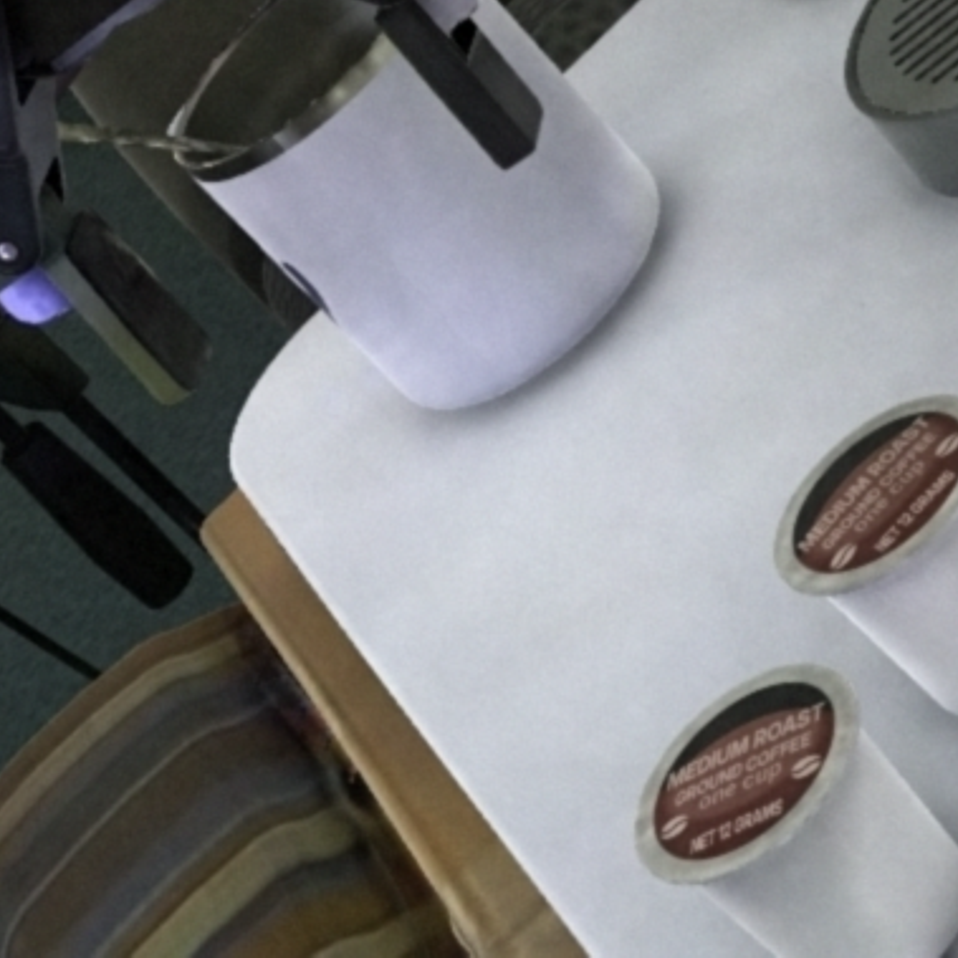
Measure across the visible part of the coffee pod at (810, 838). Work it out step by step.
Actual span ≈ 4.0 cm
Edges: (714, 902), (902, 778)
Apparent span = sqrt((902 - 714)^2 + (902 - 778)^2) = 225 px
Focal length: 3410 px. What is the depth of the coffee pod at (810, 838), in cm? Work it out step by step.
Depth = focal length * actual span / apparent span = 3410 * 4.0 / 225 = 60.6 cm
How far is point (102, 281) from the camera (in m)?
0.637
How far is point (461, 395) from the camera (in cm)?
88.6
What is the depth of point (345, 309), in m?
0.879
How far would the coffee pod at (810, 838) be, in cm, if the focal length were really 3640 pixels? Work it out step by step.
Depth = focal length * actual span / apparent span = 3640 * 4.0 / 225 = 64.7 cm
